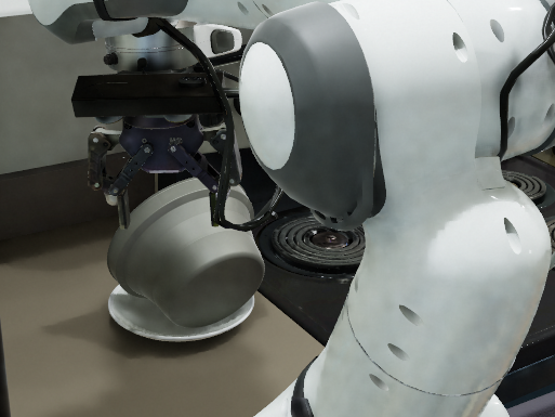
Compute the depth of the spot at pixel <66, 347> in camera coordinates. Report lengths in cm. Answer: 144.0
What's the straight distance from the spot at pixel <119, 72> over to the spot at pixel <417, 242> in cm? Answer: 51.1
Estimate how far from the lens the spot at pixel <380, 46> is. Report lengths in cm. Answer: 54.1
What distance is the spot at pixel <417, 242> from the camera at in cm? Answer: 56.5
Give the depth of the spot at pixel <174, 118> relative to the camera. Report lengths in cm. Answer: 97.2
How much distance separates the camera from the spot at pixel <62, 361> in cm? Answer: 141.0
Looking at this photo, what's the depth of the spot at pixel <119, 72> in cm? Answer: 100.2
